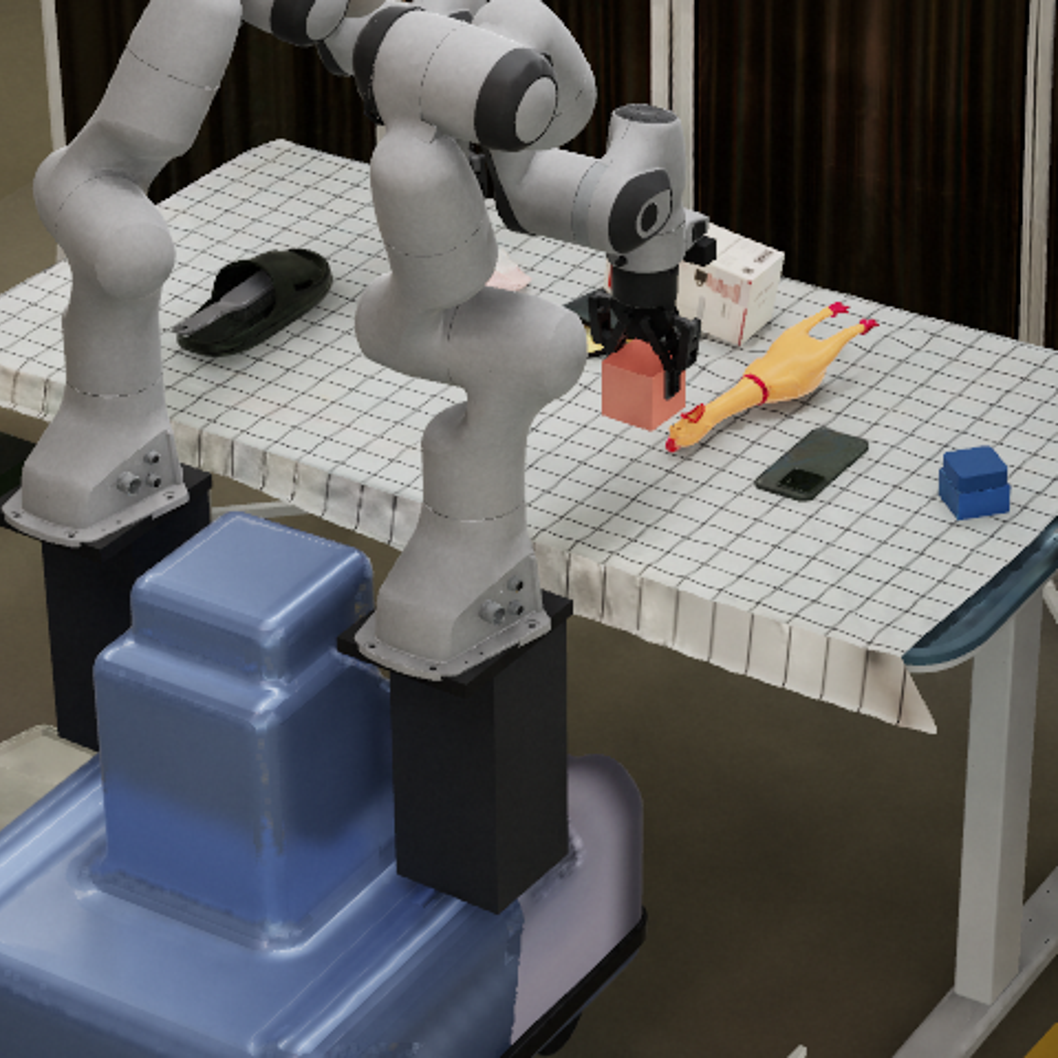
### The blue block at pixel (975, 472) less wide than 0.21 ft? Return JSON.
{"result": false}

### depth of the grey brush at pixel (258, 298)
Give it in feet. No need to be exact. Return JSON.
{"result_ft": 16}

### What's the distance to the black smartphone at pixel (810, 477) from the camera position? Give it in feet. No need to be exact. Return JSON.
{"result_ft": 15}

